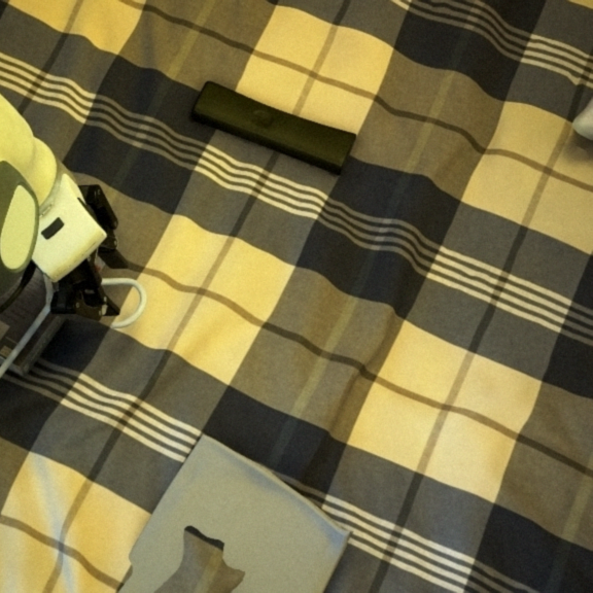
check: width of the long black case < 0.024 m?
No
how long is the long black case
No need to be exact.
0.2 m
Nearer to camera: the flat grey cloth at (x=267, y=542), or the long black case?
The flat grey cloth
